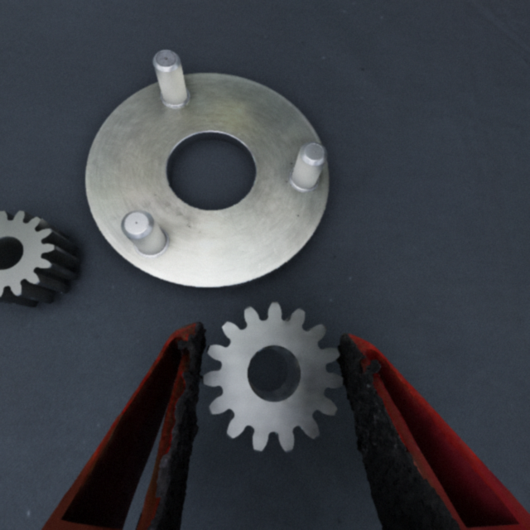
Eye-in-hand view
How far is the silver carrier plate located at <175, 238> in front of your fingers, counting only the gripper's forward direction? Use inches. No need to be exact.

3 in

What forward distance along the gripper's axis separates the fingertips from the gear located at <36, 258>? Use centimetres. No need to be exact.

5 cm

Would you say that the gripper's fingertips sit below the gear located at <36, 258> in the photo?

yes

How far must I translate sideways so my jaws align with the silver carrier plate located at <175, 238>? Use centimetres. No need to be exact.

5 cm to the left

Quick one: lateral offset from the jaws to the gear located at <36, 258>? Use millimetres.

103 mm to the left

